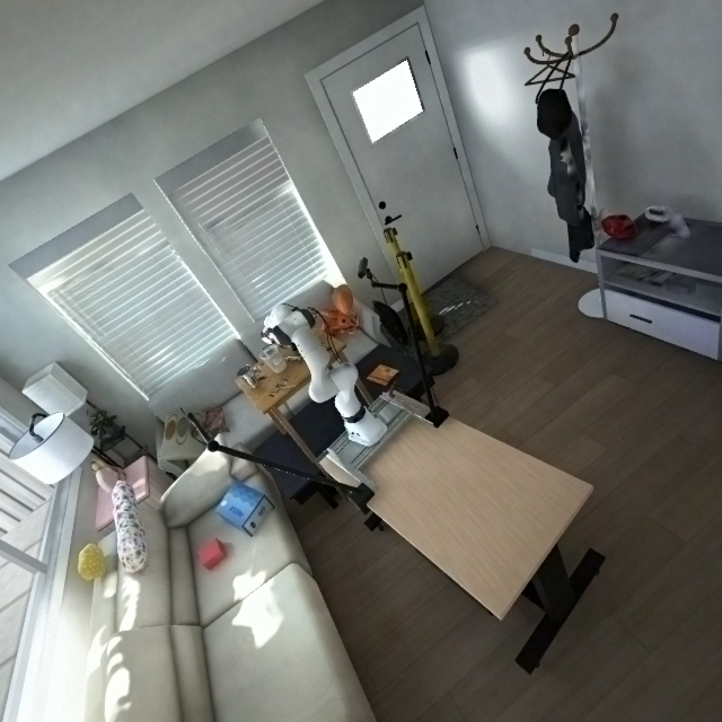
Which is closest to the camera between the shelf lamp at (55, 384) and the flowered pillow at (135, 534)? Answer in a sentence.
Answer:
Depth-wise, of the shelf lamp at (55, 384) and the flowered pillow at (135, 534), the nearer is the flowered pillow.
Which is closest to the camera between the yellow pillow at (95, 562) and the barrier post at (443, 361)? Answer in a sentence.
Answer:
Depth-wise, of the yellow pillow at (95, 562) and the barrier post at (443, 361), the nearer is the yellow pillow.
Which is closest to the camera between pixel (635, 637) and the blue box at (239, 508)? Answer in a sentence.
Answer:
Depth-wise, of pixel (635, 637) and the blue box at (239, 508), the nearer is pixel (635, 637).
